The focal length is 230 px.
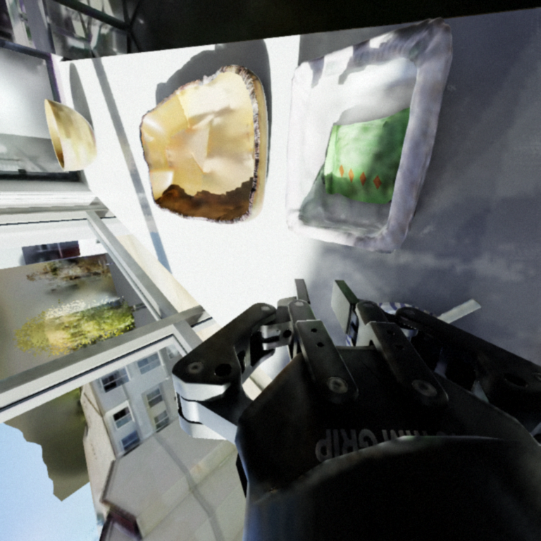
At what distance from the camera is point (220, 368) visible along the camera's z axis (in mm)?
80

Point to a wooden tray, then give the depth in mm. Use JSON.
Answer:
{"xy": [197, 160], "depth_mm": 541}

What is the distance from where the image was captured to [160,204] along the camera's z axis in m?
0.65

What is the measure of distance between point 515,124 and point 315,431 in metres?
0.31

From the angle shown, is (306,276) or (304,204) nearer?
(304,204)

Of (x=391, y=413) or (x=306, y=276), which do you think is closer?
(x=391, y=413)

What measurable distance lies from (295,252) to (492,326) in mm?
279

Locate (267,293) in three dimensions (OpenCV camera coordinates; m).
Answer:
(-0.007, 0.051, 0.507)

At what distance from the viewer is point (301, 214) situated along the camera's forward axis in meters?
0.30

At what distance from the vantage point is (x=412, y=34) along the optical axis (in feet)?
0.58

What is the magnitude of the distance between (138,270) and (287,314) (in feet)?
3.68

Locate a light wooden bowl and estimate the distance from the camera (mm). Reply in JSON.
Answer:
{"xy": [80, 141], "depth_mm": 1055}

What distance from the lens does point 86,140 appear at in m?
1.08

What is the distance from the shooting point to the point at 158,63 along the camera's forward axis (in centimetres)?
58.9

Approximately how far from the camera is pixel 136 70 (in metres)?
0.68

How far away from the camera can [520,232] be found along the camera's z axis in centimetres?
22.3

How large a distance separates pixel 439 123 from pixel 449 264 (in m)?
0.15

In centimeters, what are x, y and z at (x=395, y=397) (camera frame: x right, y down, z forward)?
(3.9, 4.0, 7.1)

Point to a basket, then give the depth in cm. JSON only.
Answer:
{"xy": [389, 58], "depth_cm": 19.5}

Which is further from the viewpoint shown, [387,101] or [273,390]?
[387,101]
